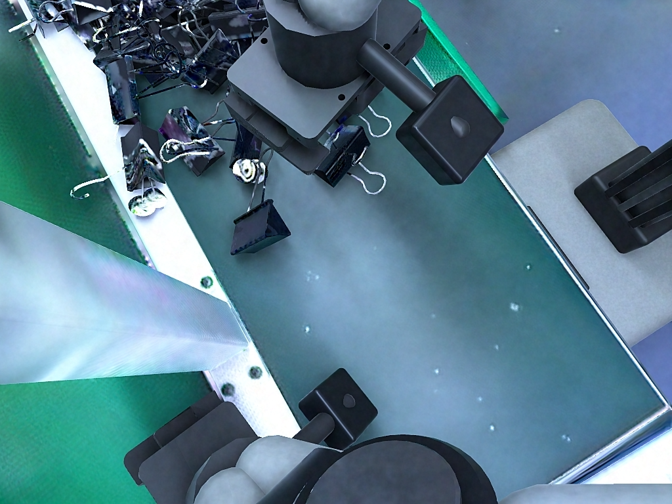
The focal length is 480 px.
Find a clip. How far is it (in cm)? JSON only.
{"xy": [137, 171], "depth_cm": 40.9}
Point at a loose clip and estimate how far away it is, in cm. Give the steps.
Location: (184, 128)
Edge pixels: (192, 113), (203, 171)
Apparent size = sqrt((203 - 192)^2 + (171 - 113)^2) = 59 px
Real size ≈ 5.0 cm
Depth = focal length * real size / apparent size = 480 * 5.0 / 59 = 40.7 cm
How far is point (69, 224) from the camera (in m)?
0.43
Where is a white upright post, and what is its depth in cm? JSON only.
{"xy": [115, 322], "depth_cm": 17.3}
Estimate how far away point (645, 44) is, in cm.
125.5
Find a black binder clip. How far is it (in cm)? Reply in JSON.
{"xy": [347, 145], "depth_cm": 40.1}
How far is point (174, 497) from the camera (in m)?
0.27
